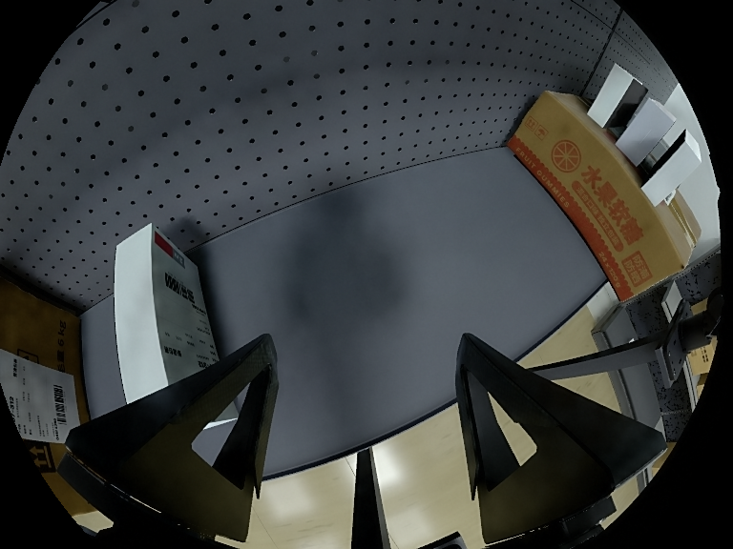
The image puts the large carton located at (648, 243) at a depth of 19.6 cm.
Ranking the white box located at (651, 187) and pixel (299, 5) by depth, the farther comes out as the white box located at (651, 187).
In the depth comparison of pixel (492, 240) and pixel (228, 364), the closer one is pixel (228, 364).
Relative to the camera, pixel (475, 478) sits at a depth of 6.5 cm.
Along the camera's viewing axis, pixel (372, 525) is 25.0 cm out.
